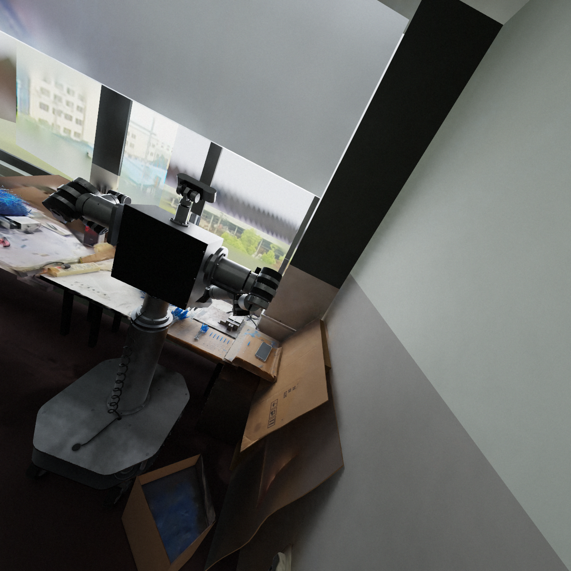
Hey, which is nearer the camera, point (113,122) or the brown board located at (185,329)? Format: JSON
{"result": "brown board located at (185,329)"}
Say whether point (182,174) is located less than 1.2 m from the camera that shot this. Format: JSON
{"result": true}
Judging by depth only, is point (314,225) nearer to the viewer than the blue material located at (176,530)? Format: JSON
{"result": false}
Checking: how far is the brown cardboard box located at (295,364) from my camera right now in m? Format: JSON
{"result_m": 1.23}
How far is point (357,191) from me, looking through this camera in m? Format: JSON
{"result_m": 1.33}
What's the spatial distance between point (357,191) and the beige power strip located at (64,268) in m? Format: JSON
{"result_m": 1.82}
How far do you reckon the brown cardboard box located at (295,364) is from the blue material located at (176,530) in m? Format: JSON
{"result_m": 0.85}
